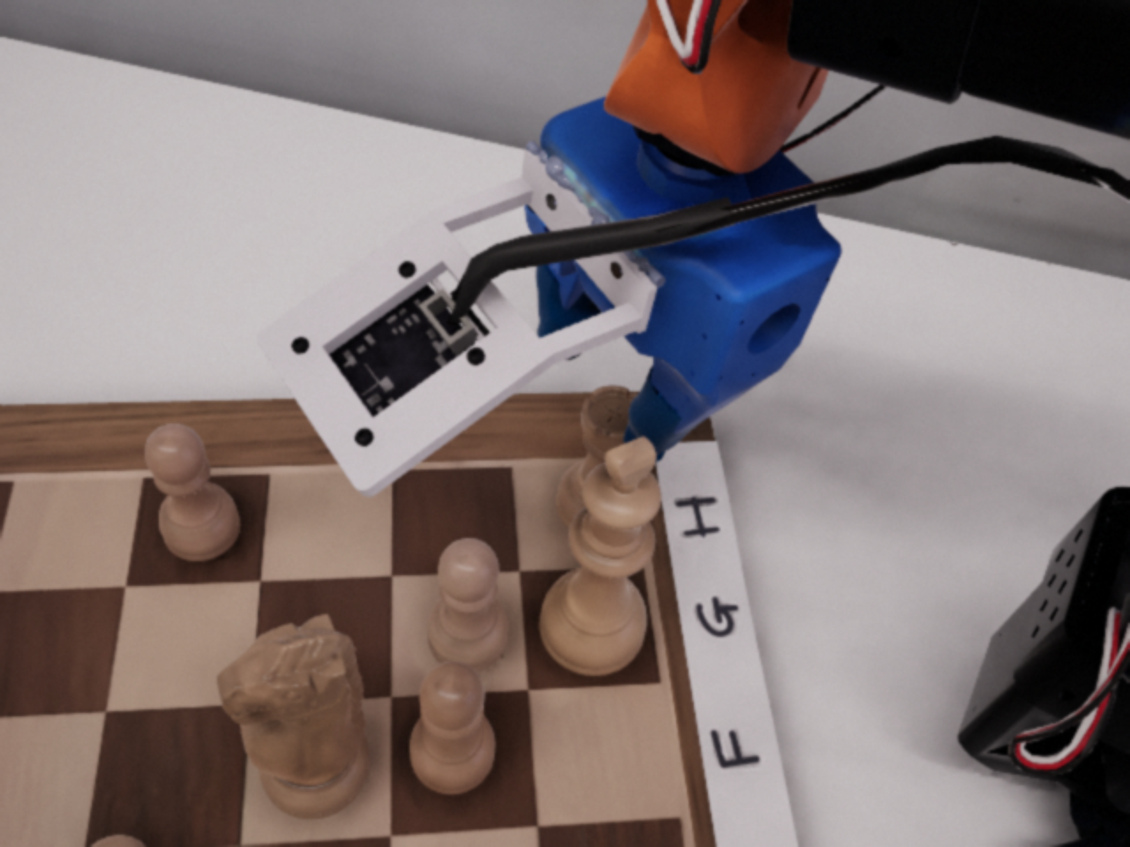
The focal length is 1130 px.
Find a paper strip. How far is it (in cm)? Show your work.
Location: (723, 729)
Edge pixels: (687, 655), (755, 641)
Size in the image = √((755 - 687)² + (655 - 641)²) = 69 px
Physical size ≈ 2.2 cm
Depth = focal length × physical size / size in the image = 1130 × 2.2 / 69 = 36.0 cm
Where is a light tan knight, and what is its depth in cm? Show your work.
Location: (302, 703)
Edge pixels: (245, 750), (363, 690)
Size in the image = √((363 - 245)² + (750 - 690)²) = 132 px
Physical size ≈ 3.2 cm
Depth = focal length × physical size / size in the image = 1130 × 3.2 / 132 = 27.4 cm
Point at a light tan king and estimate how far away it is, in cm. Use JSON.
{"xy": [590, 609], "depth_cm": 32.1}
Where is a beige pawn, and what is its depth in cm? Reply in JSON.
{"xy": [477, 639], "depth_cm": 32.3}
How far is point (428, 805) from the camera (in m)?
0.31
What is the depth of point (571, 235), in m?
0.22
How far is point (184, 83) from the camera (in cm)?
50.2
